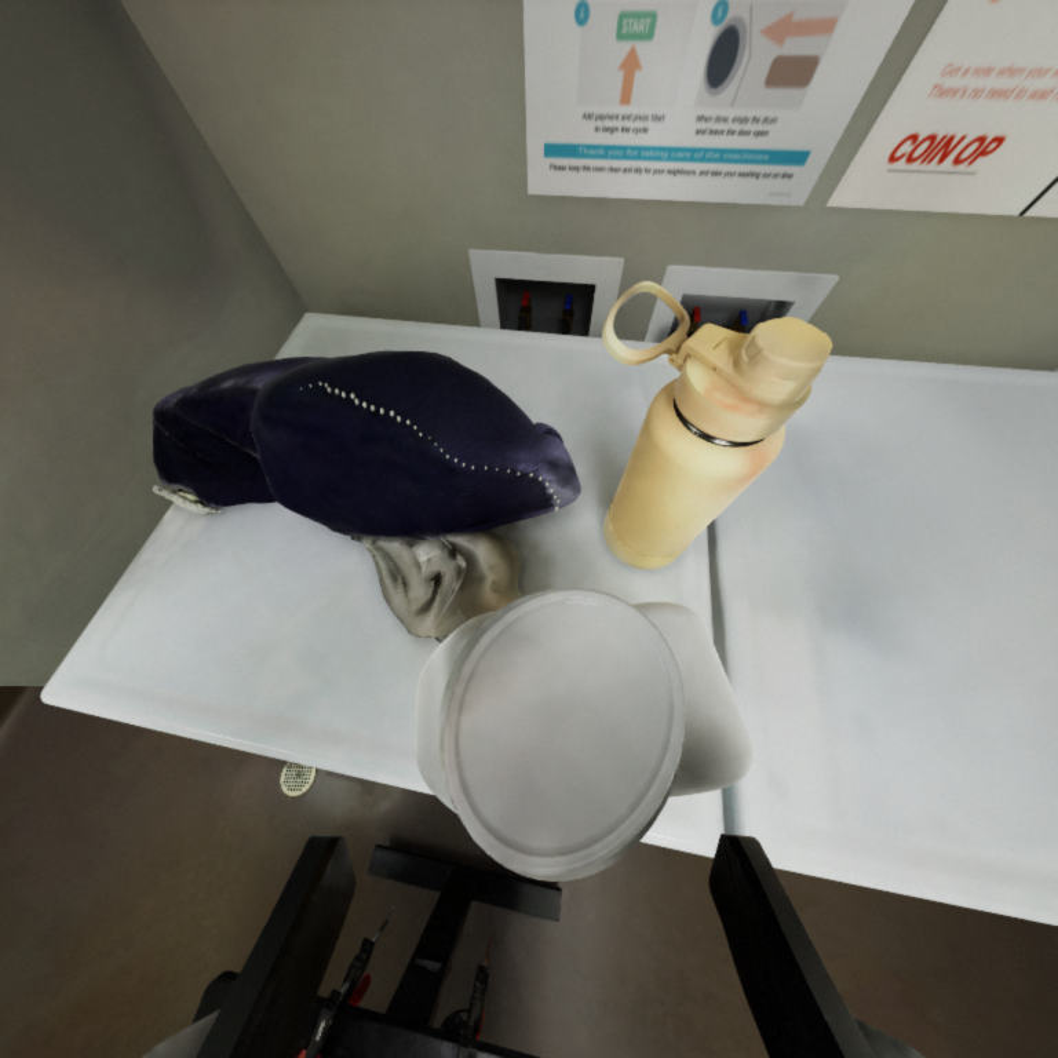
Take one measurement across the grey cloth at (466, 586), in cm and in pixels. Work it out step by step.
True size ~ 15.5 cm
Edges: (381, 589), (517, 585)
Size in the image = sqrt((517 - 381)**2 + (589 - 585)**2) = 136 px
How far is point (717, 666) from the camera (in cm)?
13.9
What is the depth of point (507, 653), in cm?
7.7
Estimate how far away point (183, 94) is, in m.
0.488
